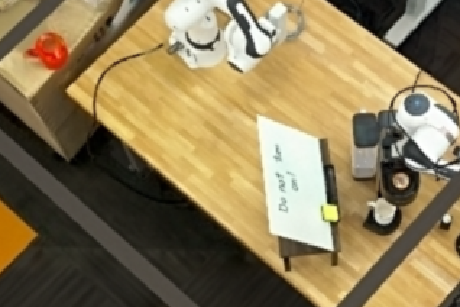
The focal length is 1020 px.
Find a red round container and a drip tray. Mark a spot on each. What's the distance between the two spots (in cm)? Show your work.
Red round container: pixel (52, 44), depth ≈ 378.8 cm
Drip tray: pixel (391, 228), depth ≈ 345.9 cm
Gap across the image ≈ 137.6 cm
Depth gap = 378.8 − 345.9 = 32.9 cm
Straight-line distance = √(gap across the image² + depth gap²) = √(137.6² + 32.9²) = 141.5 cm
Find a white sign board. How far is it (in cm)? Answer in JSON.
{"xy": [291, 173], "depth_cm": 323.9}
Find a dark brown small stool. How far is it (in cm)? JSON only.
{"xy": [301, 248], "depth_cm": 328.8}
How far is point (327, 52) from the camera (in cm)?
376.1
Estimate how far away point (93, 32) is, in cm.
385.7
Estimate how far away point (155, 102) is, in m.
3.76
